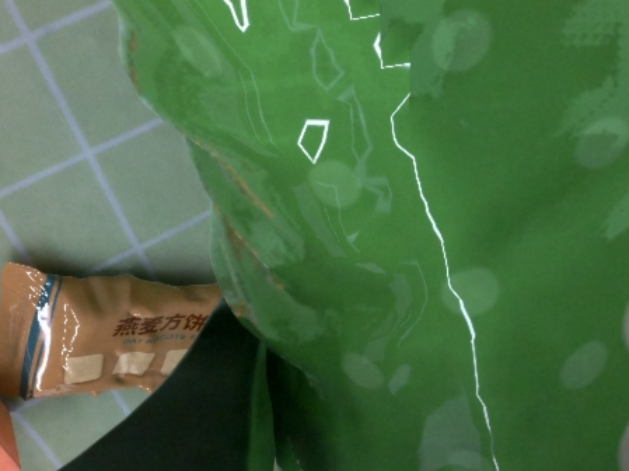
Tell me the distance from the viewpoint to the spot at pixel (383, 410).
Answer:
About 6.7 centimeters
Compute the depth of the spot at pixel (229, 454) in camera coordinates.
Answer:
About 6.9 centimeters
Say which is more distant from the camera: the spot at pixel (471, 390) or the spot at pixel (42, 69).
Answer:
The spot at pixel (42, 69)
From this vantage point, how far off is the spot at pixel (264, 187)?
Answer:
About 5.8 centimeters
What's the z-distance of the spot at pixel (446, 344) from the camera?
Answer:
About 5.9 centimeters
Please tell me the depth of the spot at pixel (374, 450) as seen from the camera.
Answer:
About 7.3 centimeters
